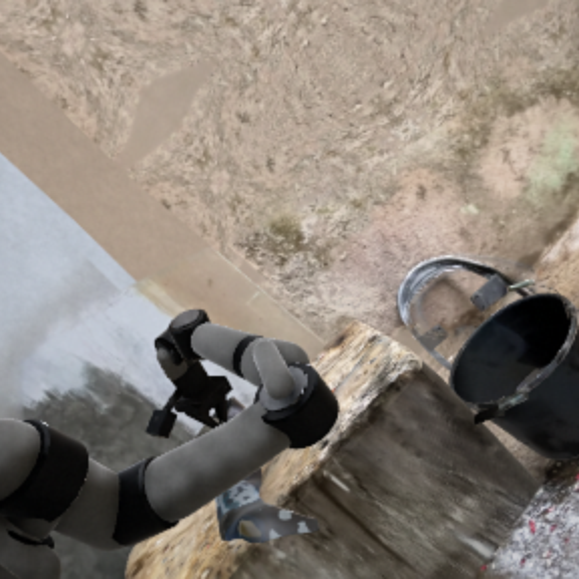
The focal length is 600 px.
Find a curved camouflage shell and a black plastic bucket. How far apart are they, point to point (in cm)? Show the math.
Curved camouflage shell: pixel (244, 499), depth ≈ 101.4 cm
Black plastic bucket: pixel (533, 372), depth ≈ 131.3 cm
Gap across the image ≈ 61.4 cm
Depth gap = 131.3 − 101.4 = 29.9 cm
Straight-line distance = √(gap across the image² + depth gap²) = √(61.4² + 29.9²) = 68.3 cm
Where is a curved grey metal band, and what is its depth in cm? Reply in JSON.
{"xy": [423, 270], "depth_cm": 166.9}
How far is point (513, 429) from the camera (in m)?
1.13
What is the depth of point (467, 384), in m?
1.26
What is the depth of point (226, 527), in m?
0.96
